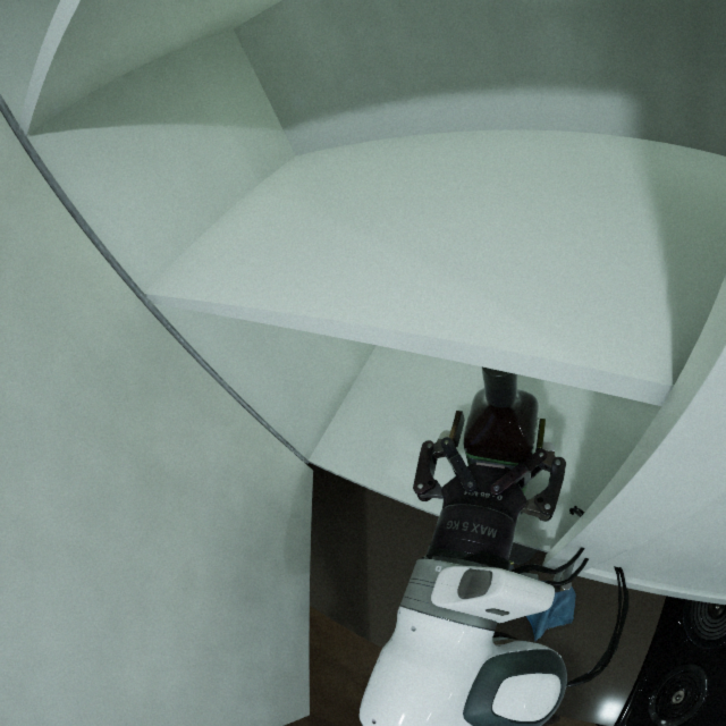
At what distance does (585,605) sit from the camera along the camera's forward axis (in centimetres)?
64.9

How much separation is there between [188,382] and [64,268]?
0.199 m

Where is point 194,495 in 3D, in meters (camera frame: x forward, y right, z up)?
(0.354, -0.187, -0.146)

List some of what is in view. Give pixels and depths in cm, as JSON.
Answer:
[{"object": "bottle", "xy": [511, 427], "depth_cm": 31.0}]

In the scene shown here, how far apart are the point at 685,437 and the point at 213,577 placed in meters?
0.433

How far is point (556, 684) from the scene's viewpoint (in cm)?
18.4

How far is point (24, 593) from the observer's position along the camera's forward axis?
0.443 ft

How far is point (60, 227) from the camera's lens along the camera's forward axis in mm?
237

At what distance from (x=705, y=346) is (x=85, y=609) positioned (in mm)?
397

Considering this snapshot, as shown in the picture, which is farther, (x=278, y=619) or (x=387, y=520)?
(x=387, y=520)

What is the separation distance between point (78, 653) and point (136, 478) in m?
0.176

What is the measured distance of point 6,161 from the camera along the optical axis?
0.550 feet

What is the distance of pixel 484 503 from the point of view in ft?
1.009

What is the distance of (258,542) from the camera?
437 mm

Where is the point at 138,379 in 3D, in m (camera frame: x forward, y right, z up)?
(0.318, -0.226, -0.017)

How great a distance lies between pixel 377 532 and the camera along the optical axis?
980 millimetres

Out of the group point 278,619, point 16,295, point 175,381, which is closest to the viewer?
point 16,295

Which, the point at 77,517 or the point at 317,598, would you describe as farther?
the point at 317,598
